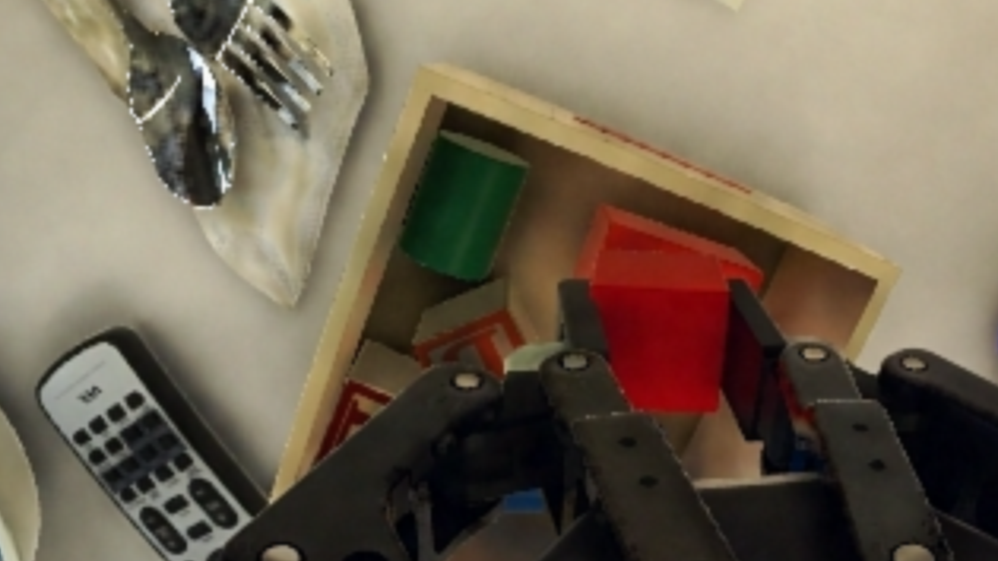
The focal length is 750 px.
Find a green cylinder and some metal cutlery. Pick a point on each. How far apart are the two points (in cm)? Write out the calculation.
Green cylinder: pixel (454, 175), depth ≈ 19.8 cm
Metal cutlery: pixel (185, 83), depth ≈ 21.7 cm
Difference across the image ≈ 9.4 cm
Depth difference = 21.7 - 19.8 = 1.9 cm
Straight-line distance = sqrt(difference across the image^2 + depth difference^2) = sqrt(9.4^2 + 1.9^2) = 9.6 cm
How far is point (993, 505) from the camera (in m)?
0.107
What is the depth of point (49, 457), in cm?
24.7
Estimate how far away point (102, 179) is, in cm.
22.6
